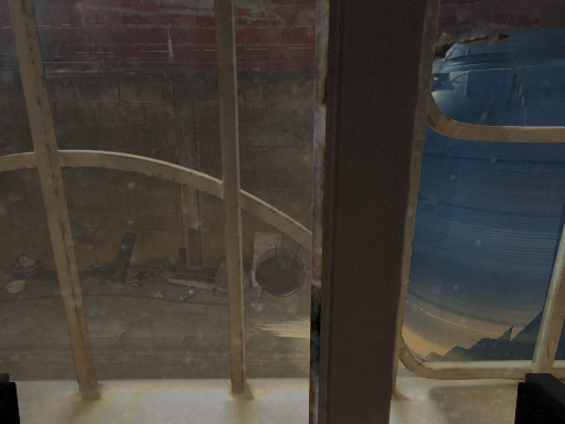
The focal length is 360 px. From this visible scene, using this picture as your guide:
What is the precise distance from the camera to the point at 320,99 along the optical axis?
13.4 cm

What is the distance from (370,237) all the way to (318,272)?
0.086ft

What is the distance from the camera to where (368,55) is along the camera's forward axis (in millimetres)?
125

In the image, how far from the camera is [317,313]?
15.6 cm

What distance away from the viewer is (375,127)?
0.131 m

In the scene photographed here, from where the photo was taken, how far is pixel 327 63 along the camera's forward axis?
128mm

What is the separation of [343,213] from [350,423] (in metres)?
0.102

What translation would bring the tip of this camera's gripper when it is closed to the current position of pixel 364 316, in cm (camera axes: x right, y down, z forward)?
(3.8, 0.6, 6.9)

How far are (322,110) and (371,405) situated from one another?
0.133 meters

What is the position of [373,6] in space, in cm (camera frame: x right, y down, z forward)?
(3.1, -7.0, 12.1)

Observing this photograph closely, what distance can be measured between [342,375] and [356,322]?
27 mm

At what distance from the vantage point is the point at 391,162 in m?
0.135

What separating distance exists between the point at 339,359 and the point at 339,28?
133 mm

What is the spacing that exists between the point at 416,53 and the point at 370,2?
0.077 ft

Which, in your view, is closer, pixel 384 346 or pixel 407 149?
pixel 407 149

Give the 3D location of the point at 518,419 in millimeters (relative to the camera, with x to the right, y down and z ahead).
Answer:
(44, 38, 66)

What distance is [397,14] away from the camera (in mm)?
122

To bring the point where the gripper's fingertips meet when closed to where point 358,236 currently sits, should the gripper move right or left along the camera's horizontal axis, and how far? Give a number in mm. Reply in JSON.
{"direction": "right", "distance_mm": 33}

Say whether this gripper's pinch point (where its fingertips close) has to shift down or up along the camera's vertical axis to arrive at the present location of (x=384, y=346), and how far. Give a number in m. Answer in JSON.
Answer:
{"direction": "down", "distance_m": 0.020}

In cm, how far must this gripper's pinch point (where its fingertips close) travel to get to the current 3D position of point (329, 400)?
9.7

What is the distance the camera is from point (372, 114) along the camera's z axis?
13.0 cm

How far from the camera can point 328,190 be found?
0.140 m

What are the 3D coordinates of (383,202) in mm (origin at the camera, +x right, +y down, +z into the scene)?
(39, -4, 139)
